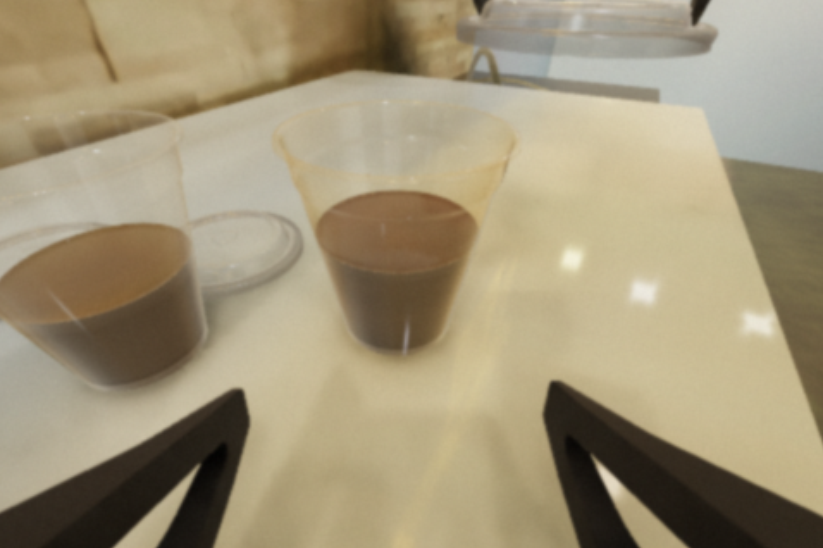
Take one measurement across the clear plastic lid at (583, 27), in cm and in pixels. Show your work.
Physical span: about 8.8 cm
Edge pixels: (456, 27), (714, 27)
Span in the image = 714 - 456 = 258 px
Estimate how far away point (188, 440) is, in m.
0.083
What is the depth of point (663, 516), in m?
0.065
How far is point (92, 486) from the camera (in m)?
0.064
